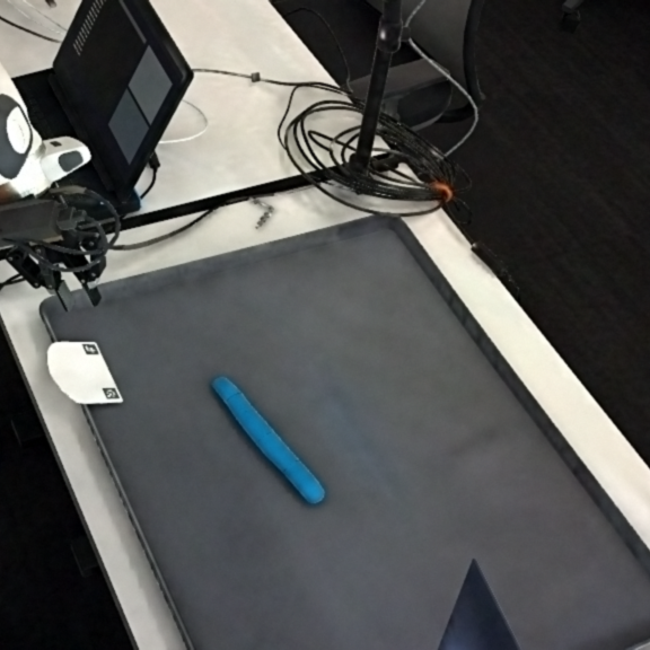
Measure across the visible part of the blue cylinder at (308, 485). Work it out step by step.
Physical size ~ 6.3 cm
Endpoints: (290, 465), (320, 499)
Apparent size = sqrt((320 - 290)**2 + (499 - 465)**2) = 45 px
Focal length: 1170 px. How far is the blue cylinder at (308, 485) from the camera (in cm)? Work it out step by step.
Depth = focal length * physical size / apparent size = 1170 * 6.3 / 45 = 163.8 cm
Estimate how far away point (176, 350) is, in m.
1.723
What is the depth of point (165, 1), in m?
2.320
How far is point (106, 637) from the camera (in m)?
2.155
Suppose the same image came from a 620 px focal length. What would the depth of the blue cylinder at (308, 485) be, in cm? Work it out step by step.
Depth = focal length * physical size / apparent size = 620 * 6.3 / 45 = 86.8 cm
